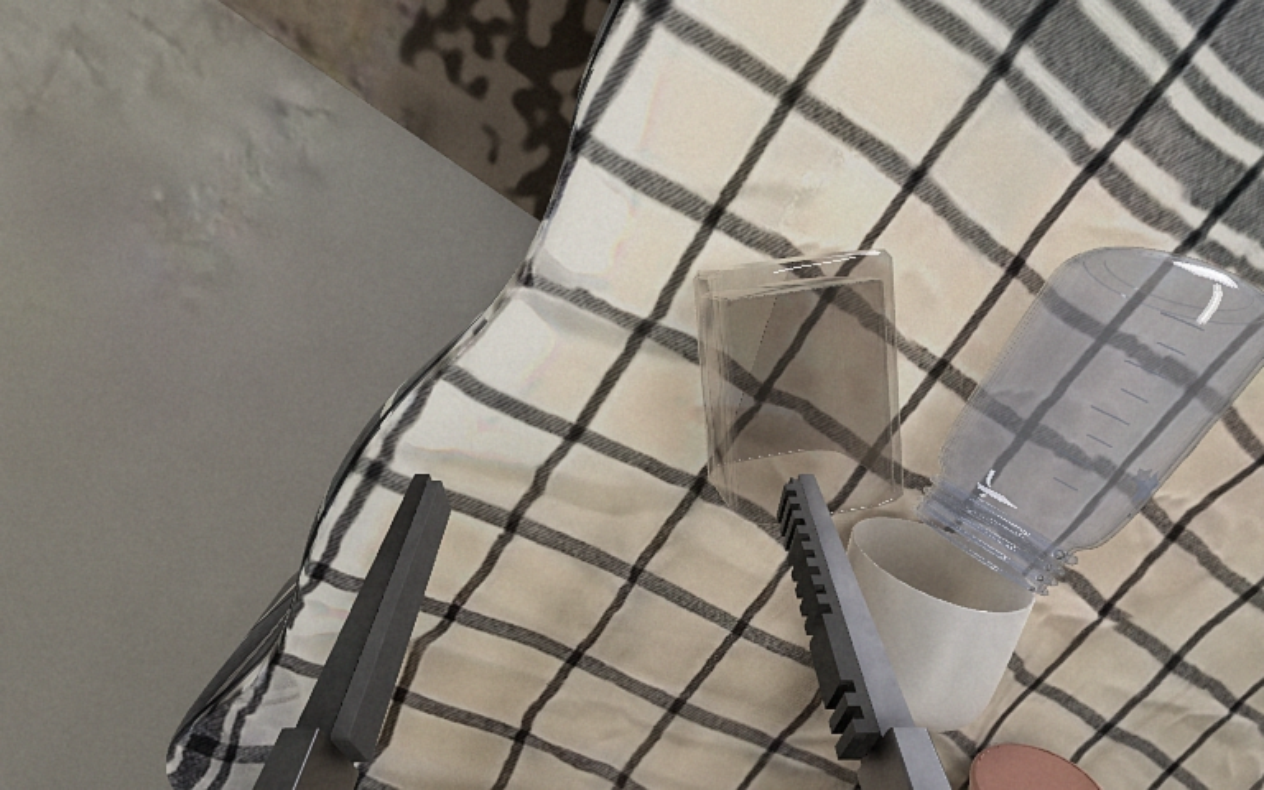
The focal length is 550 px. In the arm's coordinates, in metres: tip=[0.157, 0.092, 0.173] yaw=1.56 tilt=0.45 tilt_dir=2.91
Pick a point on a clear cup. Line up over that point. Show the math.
Clear cup: pixel (815, 323)
Where the gripper would land: (596, 395)
Gap right in the image ~ 0.066 m
Gap up in the image ~ 0.036 m
Image right, in the arm's axes = (cos(yaw), sin(yaw)) = (cos(1.56), sin(1.56)) = (0.011, 1.000)
Image up, in the arm's axes = (-sin(yaw), cos(yaw)) = (-1.000, 0.011)
Move = gap right * image right + gap up * image up = 0.066 * (0.011, 1.000) + 0.036 * (-1.000, 0.011) = (-0.035, 0.066) m
Target = tip + move = (0.157, 0.092) + (-0.035, 0.066) = (0.122, 0.158) m
Distance to move = sqrt((-0.035)**2 + 0.066**2) = 0.075 m
Already lined up (within 0.02 m)? 0.075 >= 0.02, so no
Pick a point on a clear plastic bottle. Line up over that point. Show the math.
Clear plastic bottle: pixel (1136, 331)
Where the gripper would land: (596, 395)
Gap right in the image ~ 0.179 m
Gap up in the image ~ 0.032 m
Image right, in the arm's axes = (cos(yaw), sin(yaw)) = (cos(1.56), sin(1.56)) = (0.011, 1.000)
Image up, in the arm's axes = (-sin(yaw), cos(yaw)) = (-1.000, 0.011)
Move = gap right * image right + gap up * image up = 0.179 * (0.011, 1.000) + 0.032 * (-1.000, 0.011) = (-0.030, 0.179) m
Target = tip + move = (0.157, 0.092) + (-0.030, 0.179) = (0.127, 0.271) m
Distance to move = sqrt((-0.030)**2 + 0.179**2) = 0.181 m
Already lined up (within 0.02 m)? 0.181 >= 0.02, so no
